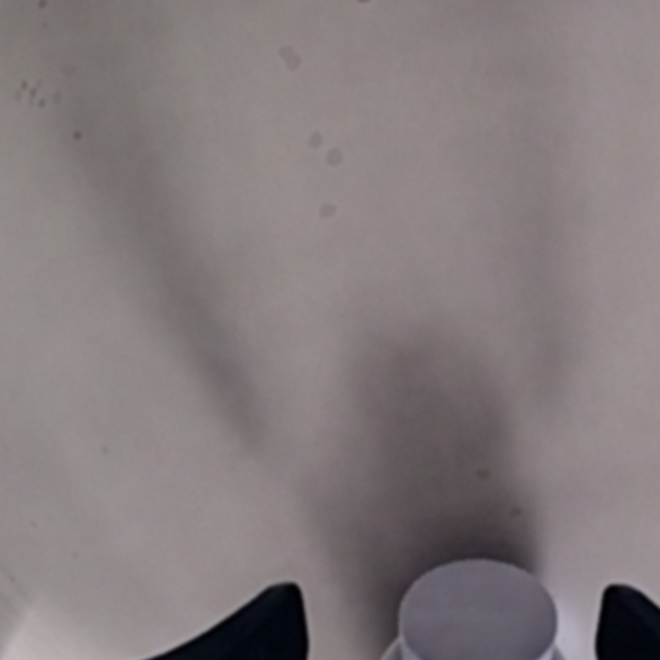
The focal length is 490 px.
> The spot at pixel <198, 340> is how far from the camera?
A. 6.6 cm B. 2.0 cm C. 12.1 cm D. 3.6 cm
C
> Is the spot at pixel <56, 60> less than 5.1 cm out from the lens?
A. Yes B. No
B
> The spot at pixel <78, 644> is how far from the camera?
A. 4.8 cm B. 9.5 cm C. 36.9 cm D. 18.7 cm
D
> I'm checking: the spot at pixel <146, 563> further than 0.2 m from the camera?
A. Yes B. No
B
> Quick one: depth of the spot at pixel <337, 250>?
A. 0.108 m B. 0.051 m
A
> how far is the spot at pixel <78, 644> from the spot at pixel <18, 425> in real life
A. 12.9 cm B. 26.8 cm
A
